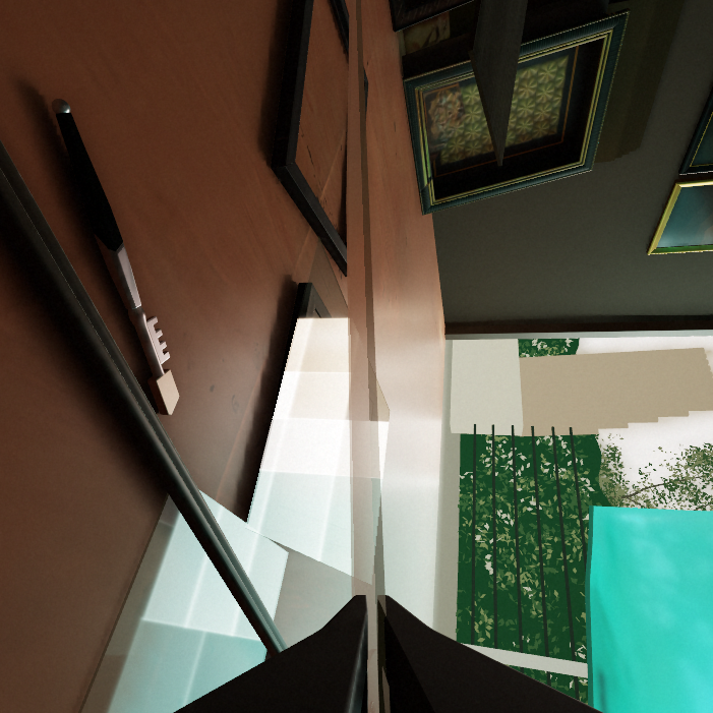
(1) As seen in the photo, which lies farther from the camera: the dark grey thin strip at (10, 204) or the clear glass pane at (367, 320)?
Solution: The dark grey thin strip is the farther one.
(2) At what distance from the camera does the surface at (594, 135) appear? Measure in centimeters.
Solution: That's 136.7cm.
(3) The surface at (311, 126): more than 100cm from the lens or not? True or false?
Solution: false
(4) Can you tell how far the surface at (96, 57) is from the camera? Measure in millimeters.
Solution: Somewhere near 237mm.
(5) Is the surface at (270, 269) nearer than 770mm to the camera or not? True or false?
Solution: true
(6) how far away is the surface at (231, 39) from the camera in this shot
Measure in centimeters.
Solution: The depth is 36.6cm.
